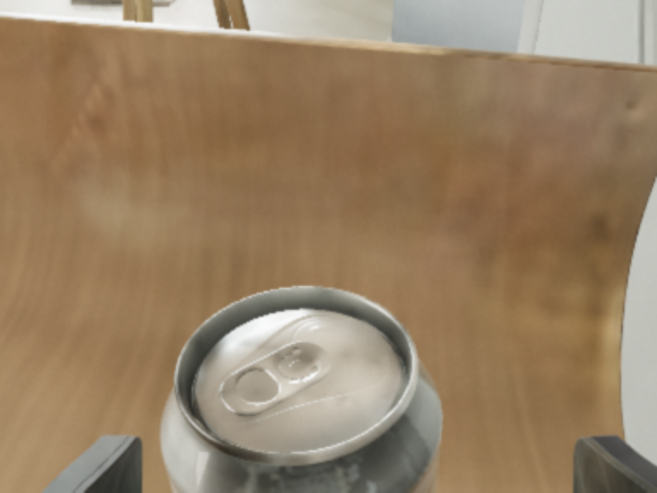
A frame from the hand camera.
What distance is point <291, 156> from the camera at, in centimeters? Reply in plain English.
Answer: The distance between the lens and point <291, 156> is 33.8 cm.
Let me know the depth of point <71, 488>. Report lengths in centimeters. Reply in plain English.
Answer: The camera is separated from point <71, 488> by 10.7 cm.
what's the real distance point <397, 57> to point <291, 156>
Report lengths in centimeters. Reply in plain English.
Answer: The real-world distance between point <397, 57> and point <291, 156> is approximately 7.5 cm.
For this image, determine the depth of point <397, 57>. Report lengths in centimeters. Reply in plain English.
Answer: Point <397, 57> is at a depth of 29.3 cm.
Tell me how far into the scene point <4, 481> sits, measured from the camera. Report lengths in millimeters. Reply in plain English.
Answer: The distance between the lens and point <4, 481> is 273 mm.
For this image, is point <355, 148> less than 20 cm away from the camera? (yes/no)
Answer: no
